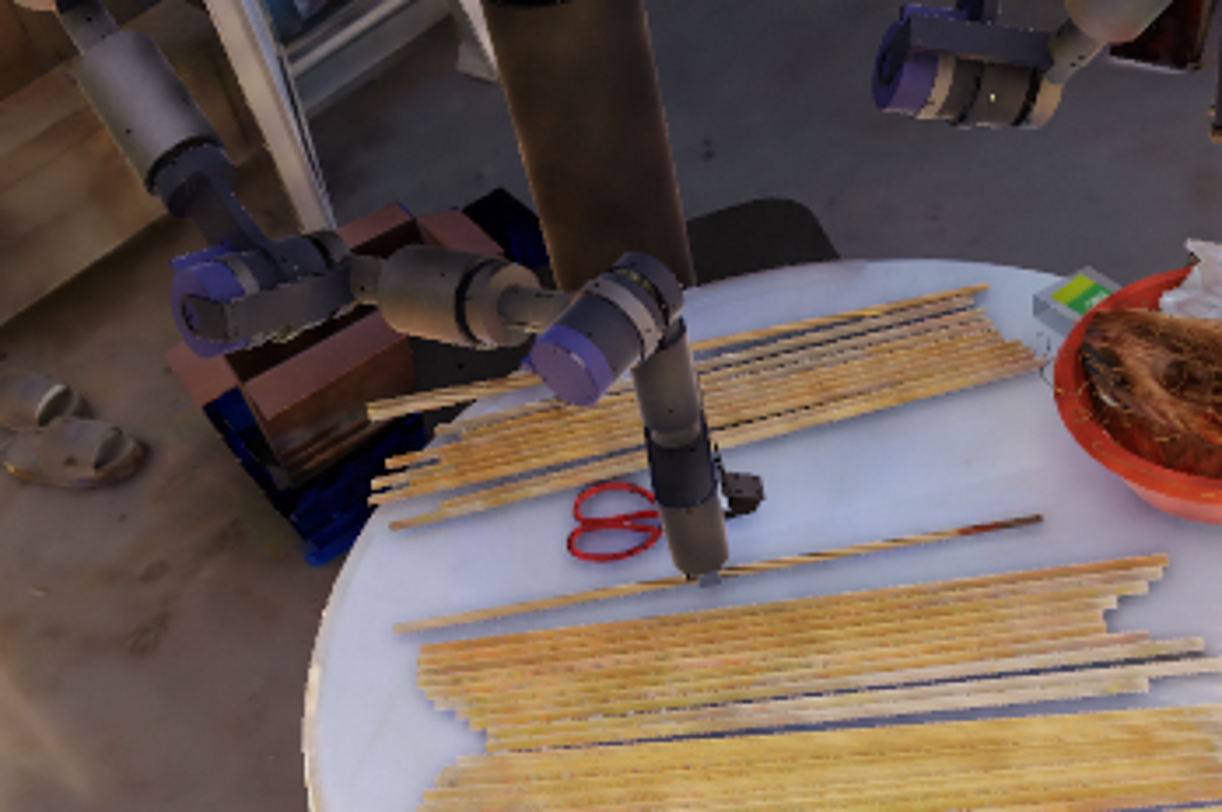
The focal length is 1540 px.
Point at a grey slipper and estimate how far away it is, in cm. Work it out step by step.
Location: (99, 446)
Edge pixels: (70, 417), (70, 486)
Size in pixels = 486 - 417 = 69 px
Real size ~ 12.3 cm
Distance from the camera = focal length * real size / size in pixels = 1540 * 12.3 / 69 = 274.5 cm
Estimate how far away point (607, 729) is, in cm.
123.2
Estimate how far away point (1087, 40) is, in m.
1.24
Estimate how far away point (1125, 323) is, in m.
1.25
